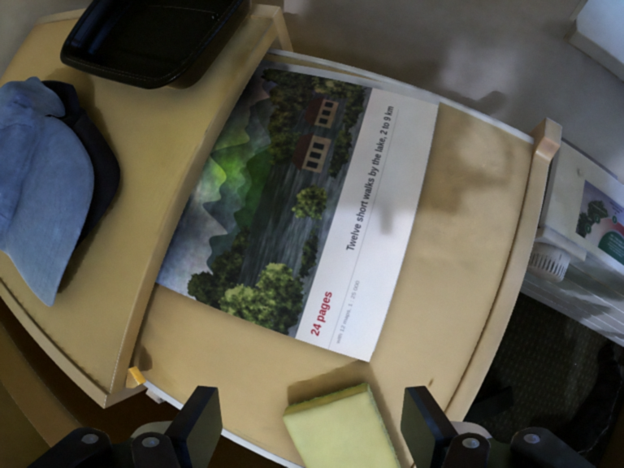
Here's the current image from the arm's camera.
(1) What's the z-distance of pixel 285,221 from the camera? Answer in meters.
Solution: ~0.241 m.
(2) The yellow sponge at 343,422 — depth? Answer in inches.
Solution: ~7.6 in.
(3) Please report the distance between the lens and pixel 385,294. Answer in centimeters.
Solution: ~22.4 cm.
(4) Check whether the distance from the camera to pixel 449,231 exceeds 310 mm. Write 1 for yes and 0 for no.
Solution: 0
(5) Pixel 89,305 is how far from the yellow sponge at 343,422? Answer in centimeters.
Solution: ~23.0 cm.
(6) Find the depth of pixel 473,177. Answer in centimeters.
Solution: ~22.9 cm.
